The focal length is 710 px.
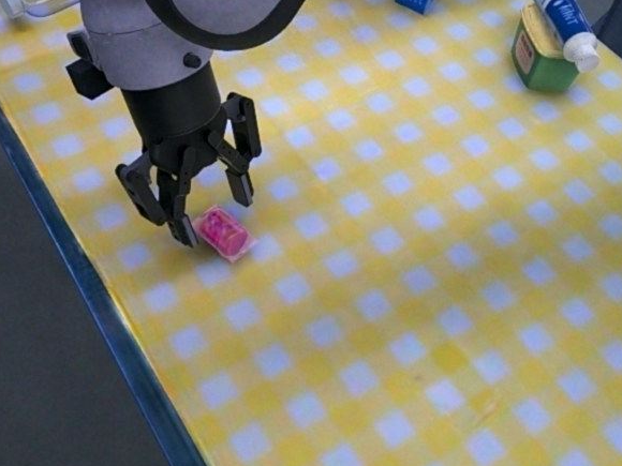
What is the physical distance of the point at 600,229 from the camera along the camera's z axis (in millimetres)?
743

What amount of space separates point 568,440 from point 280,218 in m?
0.34

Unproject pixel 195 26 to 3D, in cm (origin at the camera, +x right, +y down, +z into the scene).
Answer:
(-6.7, -12.0, 41.6)

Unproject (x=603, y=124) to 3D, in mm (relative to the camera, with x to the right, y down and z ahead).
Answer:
(339, -125, 834)

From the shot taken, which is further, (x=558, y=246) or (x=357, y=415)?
(x=558, y=246)

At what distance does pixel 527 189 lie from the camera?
2.515ft

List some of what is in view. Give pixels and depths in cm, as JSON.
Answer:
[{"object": "pink wrapped candy", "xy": [219, 235], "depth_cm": 66.5}, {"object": "toothpaste tube", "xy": [558, 13], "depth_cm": 80.0}]

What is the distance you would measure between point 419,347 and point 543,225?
203 mm

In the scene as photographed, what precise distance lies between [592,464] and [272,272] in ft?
1.07

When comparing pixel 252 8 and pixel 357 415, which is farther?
pixel 357 415

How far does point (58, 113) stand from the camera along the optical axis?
2.541 ft

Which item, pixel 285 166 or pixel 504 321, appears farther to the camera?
pixel 285 166

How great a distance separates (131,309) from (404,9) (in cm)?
53.7

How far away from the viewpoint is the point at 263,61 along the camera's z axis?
84.8 cm

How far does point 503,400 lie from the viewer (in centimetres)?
62.2

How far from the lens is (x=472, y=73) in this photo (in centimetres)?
86.6

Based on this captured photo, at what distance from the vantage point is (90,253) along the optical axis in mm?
675

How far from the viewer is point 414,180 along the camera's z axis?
2.495 feet
